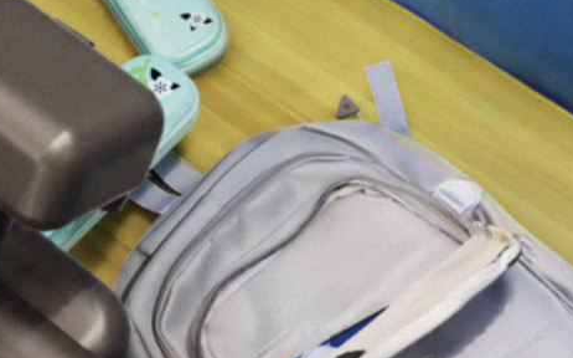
Range to the spot at pixel (132, 297)?
Approx. 2.39 m.
Give an estimate of the distance between the spot at pixel (139, 112) and the spot at pixel (106, 344).
Approx. 0.16 m.
Work out whether the spot at pixel (139, 112) or the spot at pixel (432, 119) is the more distant one.
The spot at pixel (432, 119).
Do you think the spot at pixel (246, 121) or the spot at pixel (106, 344) is closer to the camera?
The spot at pixel (106, 344).
